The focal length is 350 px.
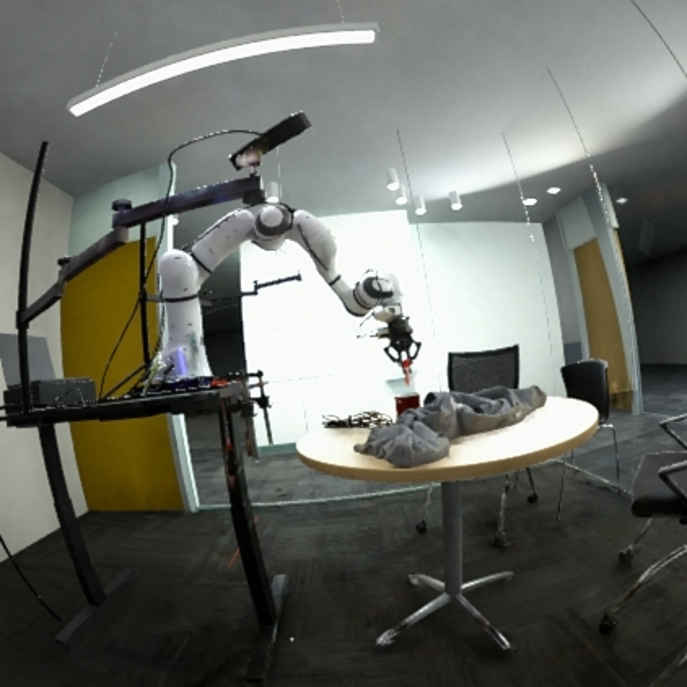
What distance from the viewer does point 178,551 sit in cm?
164.5

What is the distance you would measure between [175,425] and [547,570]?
8.013 ft

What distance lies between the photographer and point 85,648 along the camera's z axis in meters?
0.715

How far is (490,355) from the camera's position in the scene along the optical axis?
195.8 centimetres

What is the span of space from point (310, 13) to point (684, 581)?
306.1 centimetres

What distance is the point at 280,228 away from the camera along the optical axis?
103.2 centimetres

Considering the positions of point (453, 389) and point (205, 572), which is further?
point (453, 389)

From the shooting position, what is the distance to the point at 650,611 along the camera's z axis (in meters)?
0.615

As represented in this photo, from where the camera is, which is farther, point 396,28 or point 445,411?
point 396,28

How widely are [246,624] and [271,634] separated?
0.225 meters

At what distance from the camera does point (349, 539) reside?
173.0cm

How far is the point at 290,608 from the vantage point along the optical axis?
1140 millimetres

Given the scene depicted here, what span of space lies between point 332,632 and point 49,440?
4.240ft

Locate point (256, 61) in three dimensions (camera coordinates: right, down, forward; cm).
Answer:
(-51.4, -169.2, 160.0)

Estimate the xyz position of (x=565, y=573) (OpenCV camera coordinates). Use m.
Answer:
(0.917, 0.924, 1.024)

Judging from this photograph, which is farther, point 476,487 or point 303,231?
point 476,487

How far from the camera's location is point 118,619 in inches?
37.38

